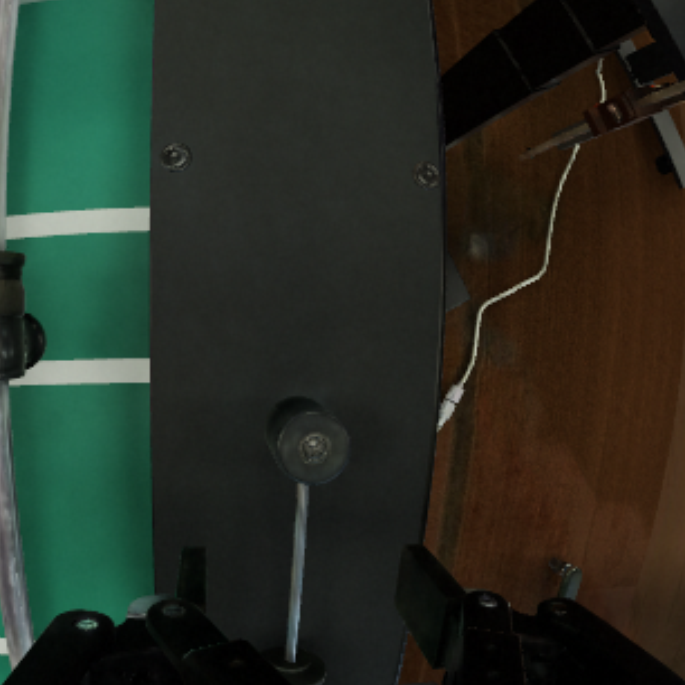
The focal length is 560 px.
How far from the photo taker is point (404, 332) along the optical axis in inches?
8.83

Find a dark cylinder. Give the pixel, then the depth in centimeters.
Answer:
(325, 437), 18.5 centimeters

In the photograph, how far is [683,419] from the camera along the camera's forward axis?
1.347m

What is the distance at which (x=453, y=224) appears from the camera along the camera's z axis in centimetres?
115.1

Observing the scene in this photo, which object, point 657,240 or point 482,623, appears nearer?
point 482,623

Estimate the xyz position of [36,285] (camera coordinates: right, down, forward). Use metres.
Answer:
(-0.172, -0.040, 0.292)

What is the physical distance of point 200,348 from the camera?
20.5 centimetres

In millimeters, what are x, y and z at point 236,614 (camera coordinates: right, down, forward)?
(-42, 113, 212)

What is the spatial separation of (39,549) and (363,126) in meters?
0.301

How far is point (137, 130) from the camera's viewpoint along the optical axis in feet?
0.998

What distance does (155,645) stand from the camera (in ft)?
0.321

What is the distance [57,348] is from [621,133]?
140.8 cm

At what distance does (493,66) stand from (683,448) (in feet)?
3.986

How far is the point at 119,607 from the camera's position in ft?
1.014

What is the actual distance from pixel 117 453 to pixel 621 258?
128.7cm

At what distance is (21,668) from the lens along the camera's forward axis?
0.074 metres

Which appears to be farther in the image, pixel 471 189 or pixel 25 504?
pixel 471 189

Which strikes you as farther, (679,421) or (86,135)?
(679,421)
